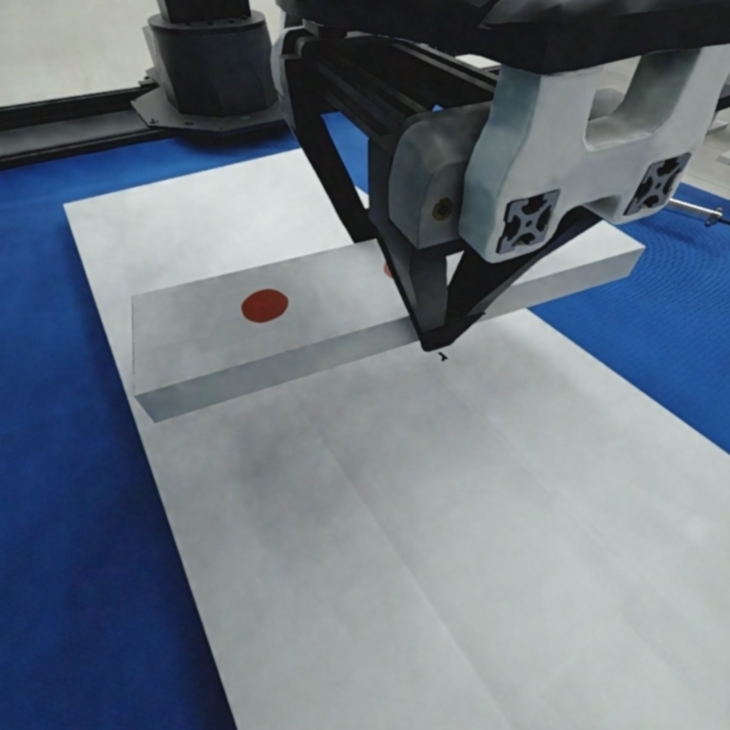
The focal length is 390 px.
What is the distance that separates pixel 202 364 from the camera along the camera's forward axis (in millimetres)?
133

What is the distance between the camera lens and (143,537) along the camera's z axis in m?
0.168

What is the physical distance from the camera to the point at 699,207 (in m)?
0.319

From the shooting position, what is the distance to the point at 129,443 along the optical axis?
0.198 meters

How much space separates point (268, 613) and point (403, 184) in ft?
0.464

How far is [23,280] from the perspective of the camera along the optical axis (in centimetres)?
28.3

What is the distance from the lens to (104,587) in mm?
156

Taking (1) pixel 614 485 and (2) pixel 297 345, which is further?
(1) pixel 614 485

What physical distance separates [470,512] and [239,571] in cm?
9.2

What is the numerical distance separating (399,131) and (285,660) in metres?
0.159

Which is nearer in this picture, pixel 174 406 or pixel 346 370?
pixel 174 406

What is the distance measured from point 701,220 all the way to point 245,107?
1.511 feet

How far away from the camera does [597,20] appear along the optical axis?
49mm

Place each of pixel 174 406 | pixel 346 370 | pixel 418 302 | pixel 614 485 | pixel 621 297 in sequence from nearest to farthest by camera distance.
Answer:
pixel 418 302, pixel 174 406, pixel 614 485, pixel 346 370, pixel 621 297

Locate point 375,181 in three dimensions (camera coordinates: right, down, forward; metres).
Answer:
(0.002, -0.042, 0.089)

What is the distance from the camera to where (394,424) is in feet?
0.612

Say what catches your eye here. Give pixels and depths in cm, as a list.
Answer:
- white block [333,313]: 15.0 cm

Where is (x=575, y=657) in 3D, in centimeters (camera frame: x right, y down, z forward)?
(6.9, 9.6, 12.9)
